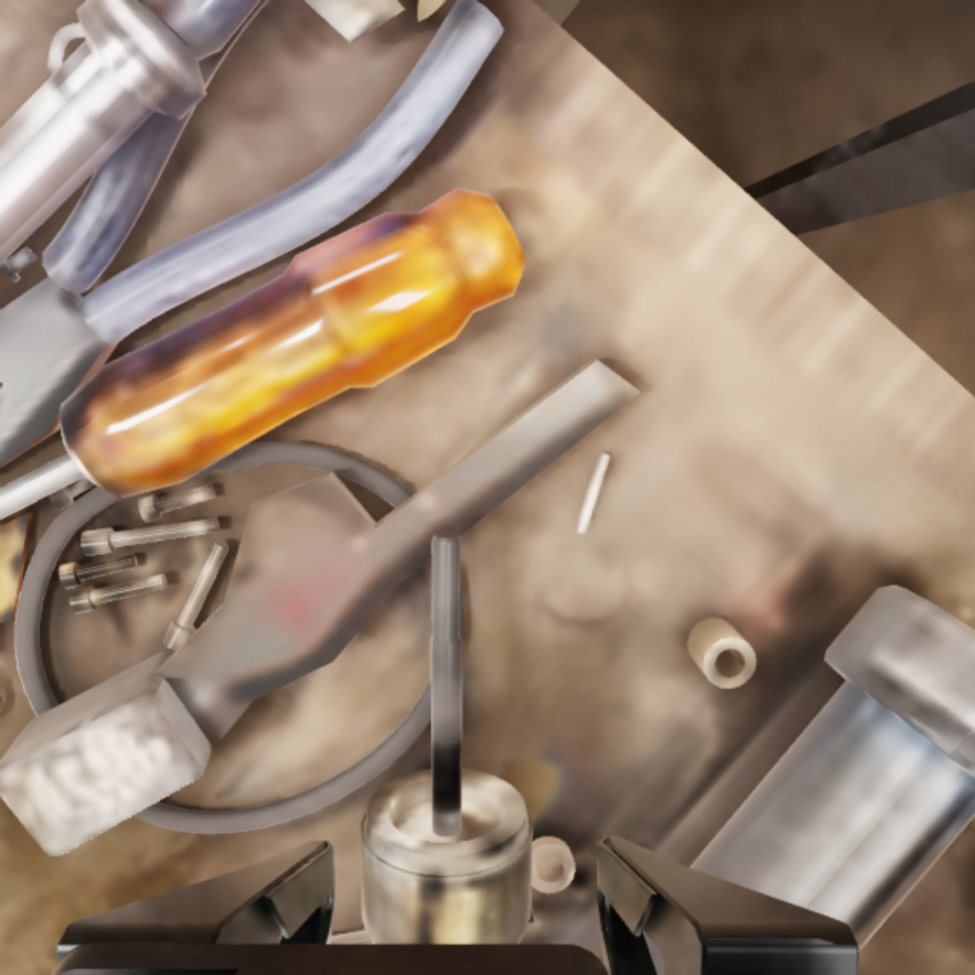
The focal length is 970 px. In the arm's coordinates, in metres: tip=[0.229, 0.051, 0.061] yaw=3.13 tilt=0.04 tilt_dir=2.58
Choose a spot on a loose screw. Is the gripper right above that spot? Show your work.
Loose screw: at (93, 543)
Going straight down, the gripper lands at: (467, 802)
Gap right in the image ≈ -0.084 m
Gap up in the image ≈ 0.065 m
Image right, in the arm's axes = (cos(yaw), sin(yaw)) = (cos(3.13), sin(3.13)) = (-1.000, 0.012)
Image up, in the arm's axes = (-sin(yaw), cos(yaw)) = (-0.012, -1.000)
Move = gap right × image right + gap up × image up = -0.084 × (-1.000, 0.012) + 0.065 × (-0.012, -1.000) = (0.083, -0.066) m
Goal = tip + move = (0.229, 0.051) + (0.083, -0.066) = (0.312, -0.015) m
Length of the move = √(0.083² + (-0.066)²) = 0.106 m
Lined up (within 0.02 m)? 0.106 ≥ 0.02, so no
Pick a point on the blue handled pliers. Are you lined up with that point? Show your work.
Blue handled pliers: at (44, 363)
Going straight down, the gripper lands at: (467, 802)
Gap right in the image ≈ -0.091 m
Gap up in the image ≈ 0.105 m
Image right, in the arm's axes = (cos(yaw), sin(yaw)) = (cos(3.13), sin(3.13)) = (-1.000, 0.012)
Image up, in the arm's axes = (-sin(yaw), cos(yaw)) = (-0.012, -1.000)
Move = gap right × image right + gap up × image up = -0.091 × (-1.000, 0.012) + 0.105 × (-0.012, -1.000) = (0.090, -0.106) m
Goal = tip + move = (0.229, 0.051) + (0.090, -0.106) = (0.319, -0.055) m
Length of the move = √(0.090² + (-0.106)²) = 0.139 m
Lined up (within 0.02 m)? 0.139 ≥ 0.02, so no
